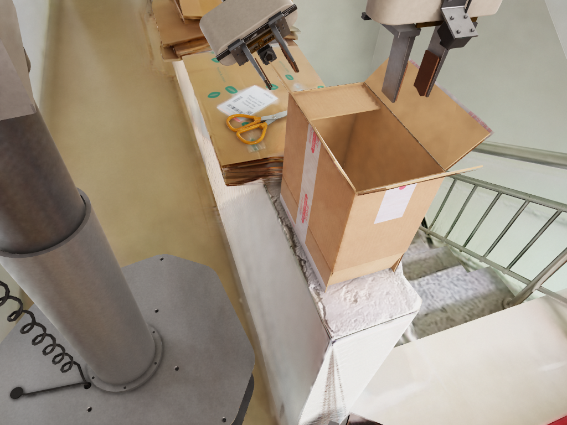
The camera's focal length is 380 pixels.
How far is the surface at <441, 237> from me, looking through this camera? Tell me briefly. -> It's roughly 222.2 cm from the lens.
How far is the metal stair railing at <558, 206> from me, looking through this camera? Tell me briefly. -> It's roughly 148.5 cm from the lens.
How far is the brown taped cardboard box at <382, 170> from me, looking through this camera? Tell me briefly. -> It's roughly 67.2 cm from the lens.
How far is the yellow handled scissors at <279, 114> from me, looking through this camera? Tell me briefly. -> It's roughly 88.9 cm from the lens.
